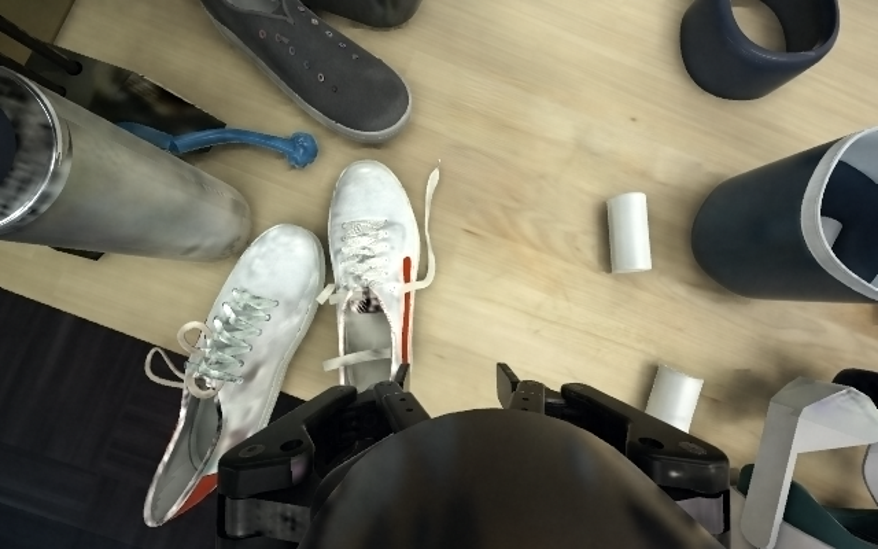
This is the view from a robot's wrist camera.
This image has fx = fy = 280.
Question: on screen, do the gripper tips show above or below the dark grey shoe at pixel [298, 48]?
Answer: Below.

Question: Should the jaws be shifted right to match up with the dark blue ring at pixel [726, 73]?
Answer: yes

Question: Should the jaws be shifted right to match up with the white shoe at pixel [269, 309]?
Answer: no

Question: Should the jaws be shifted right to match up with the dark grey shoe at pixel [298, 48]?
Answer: no

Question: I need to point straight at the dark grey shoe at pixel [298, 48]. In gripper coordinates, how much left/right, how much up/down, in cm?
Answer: Left: 13.6 centimeters and up: 27.2 centimeters.

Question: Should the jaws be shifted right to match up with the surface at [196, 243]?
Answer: no

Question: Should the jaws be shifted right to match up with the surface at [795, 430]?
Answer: yes

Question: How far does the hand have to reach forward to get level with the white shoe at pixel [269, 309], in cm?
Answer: Approximately 6.3 centimeters.

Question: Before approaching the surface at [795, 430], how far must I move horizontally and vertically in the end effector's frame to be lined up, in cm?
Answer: Right: 30.7 centimeters and down: 7.0 centimeters.

